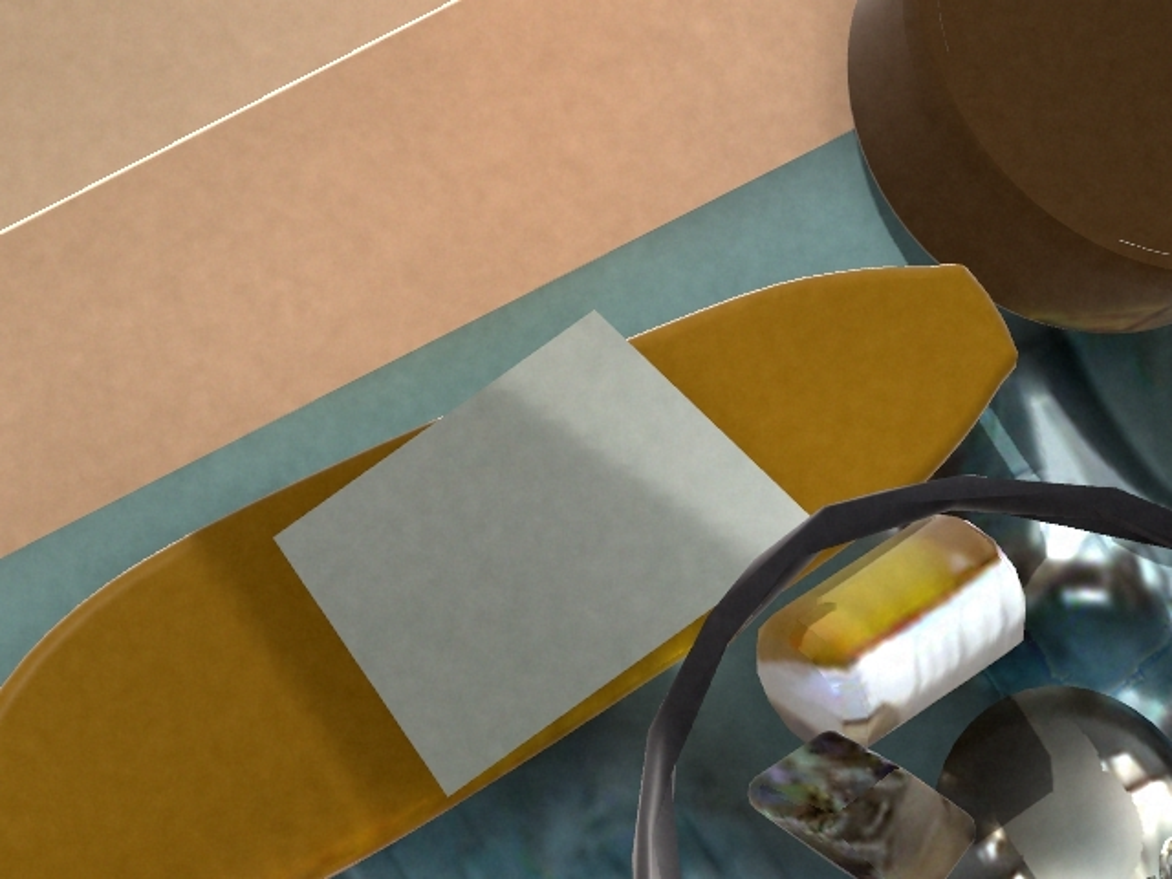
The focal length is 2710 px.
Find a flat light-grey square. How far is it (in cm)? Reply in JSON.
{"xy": [504, 597], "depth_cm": 50.3}
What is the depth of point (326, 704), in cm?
49.6
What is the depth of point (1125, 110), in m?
0.577
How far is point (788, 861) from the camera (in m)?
0.552
